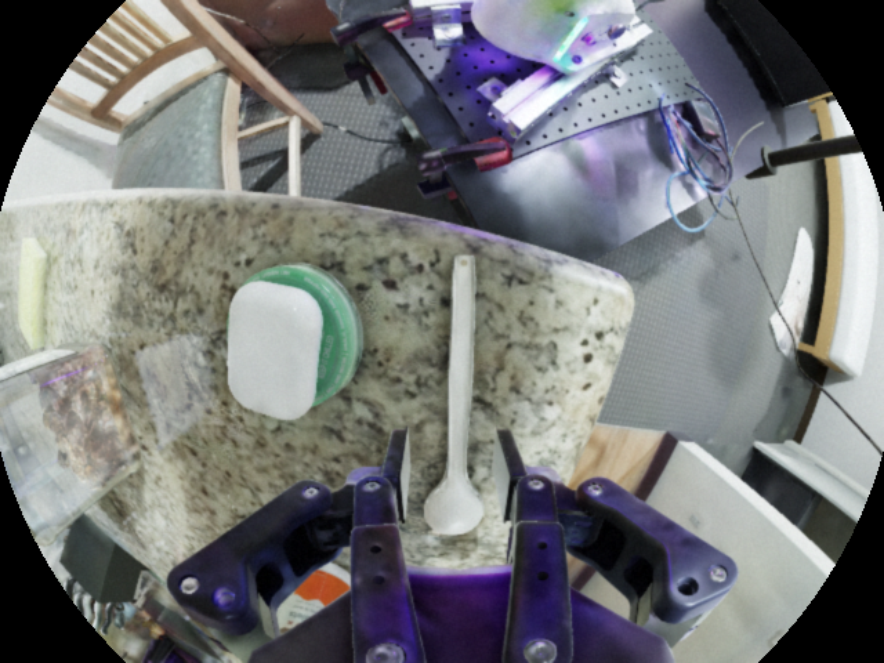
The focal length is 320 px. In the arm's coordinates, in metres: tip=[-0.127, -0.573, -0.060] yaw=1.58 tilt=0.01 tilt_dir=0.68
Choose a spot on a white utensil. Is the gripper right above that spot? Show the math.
White utensil: at (462, 504)
Spot straight below the gripper: (448, 423)
Gap right in the picture ≈ 0.008 m
Gap up in the picture ≈ -0.049 m
Picture right, in the arm's axes = (cos(yaw), sin(yaw)) = (cos(1.58), sin(1.58)) = (-0.009, 1.000)
Picture up, in the arm's axes = (-sin(yaw), cos(yaw)) = (-1.000, -0.009)
Move = gap right × picture right + gap up × picture up = 0.008 × (-0.009, 1.000) + (-0.049) × (-1.000, -0.009) = (0.049, 0.008) m
Goal = tip + move = (-0.127, -0.573) + (0.049, 0.008) = (-0.078, -0.565) m
Distance to move = √(0.049² + 0.008²) = 0.050 m
Lined up (within 0.02 m)? 0.050 ≥ 0.02, so no
